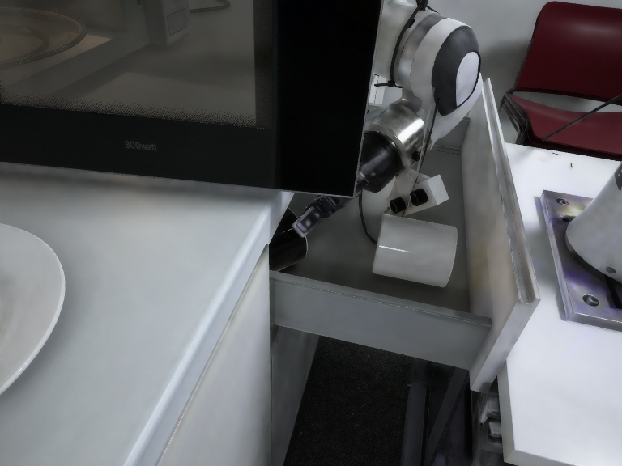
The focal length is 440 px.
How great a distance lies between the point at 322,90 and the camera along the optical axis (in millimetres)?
315

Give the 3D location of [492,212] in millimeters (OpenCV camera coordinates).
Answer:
(230, -26, 552)

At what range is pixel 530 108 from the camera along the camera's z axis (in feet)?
5.332

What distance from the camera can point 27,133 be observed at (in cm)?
36.0

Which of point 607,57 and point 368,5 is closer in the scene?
point 368,5

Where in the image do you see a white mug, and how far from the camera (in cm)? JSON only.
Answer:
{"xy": [415, 256], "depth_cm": 54.4}

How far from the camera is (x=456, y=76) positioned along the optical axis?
0.520 meters

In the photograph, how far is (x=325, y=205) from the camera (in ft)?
1.747

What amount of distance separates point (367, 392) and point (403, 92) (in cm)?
91.3

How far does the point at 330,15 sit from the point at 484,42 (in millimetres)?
1919

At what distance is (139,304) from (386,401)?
1075 mm

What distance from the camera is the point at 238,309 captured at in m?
0.364

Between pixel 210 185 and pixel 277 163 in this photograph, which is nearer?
pixel 277 163

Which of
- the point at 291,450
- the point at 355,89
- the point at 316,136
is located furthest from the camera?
the point at 291,450

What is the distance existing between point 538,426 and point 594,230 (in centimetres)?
26.6

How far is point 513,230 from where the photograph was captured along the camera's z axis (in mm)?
482

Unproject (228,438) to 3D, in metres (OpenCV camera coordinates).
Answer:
(-0.078, 0.196, 0.415)

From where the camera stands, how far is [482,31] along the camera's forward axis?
1884 millimetres
